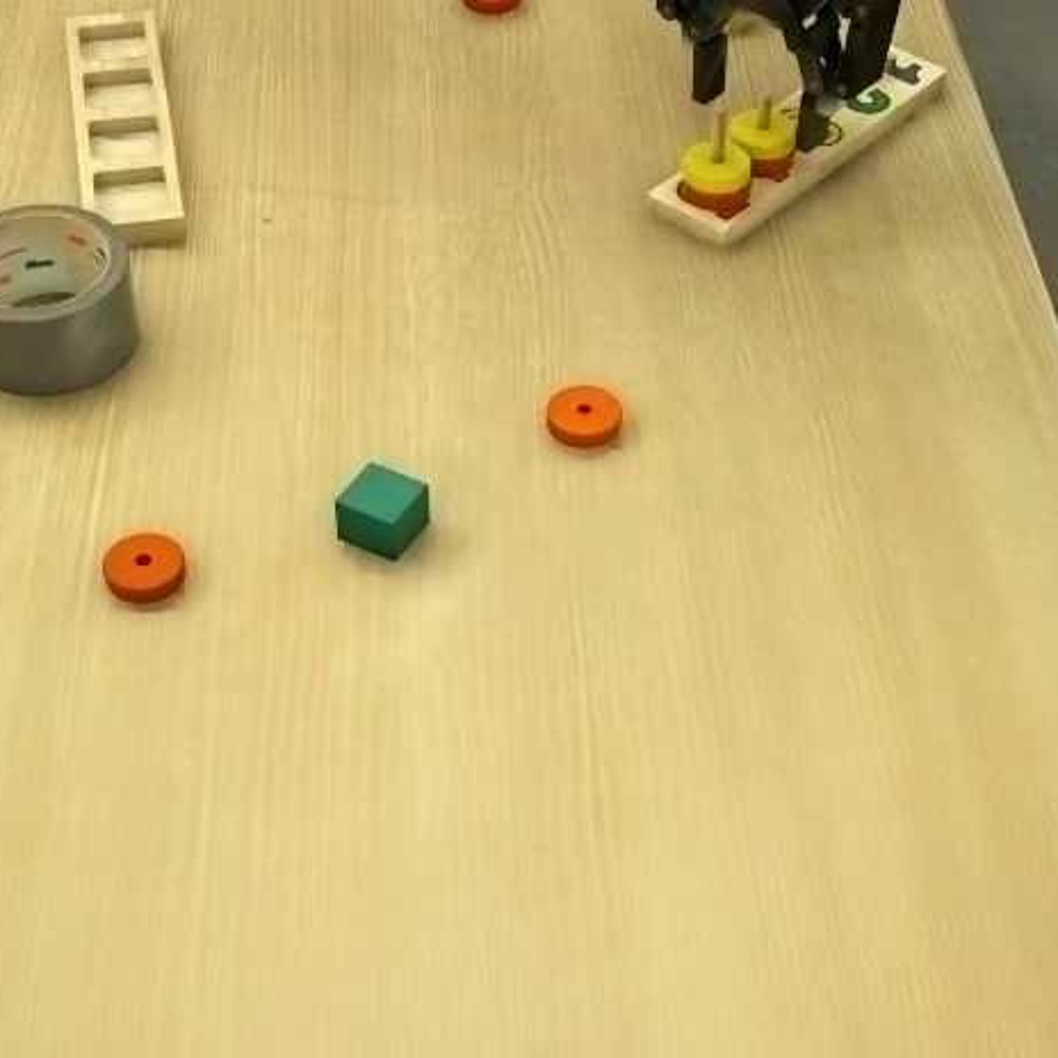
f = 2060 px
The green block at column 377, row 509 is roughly 1.7 inches across.
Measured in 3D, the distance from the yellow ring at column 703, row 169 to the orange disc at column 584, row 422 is 7.6 inches.
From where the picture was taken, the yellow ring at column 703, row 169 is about 43.5 inches away.
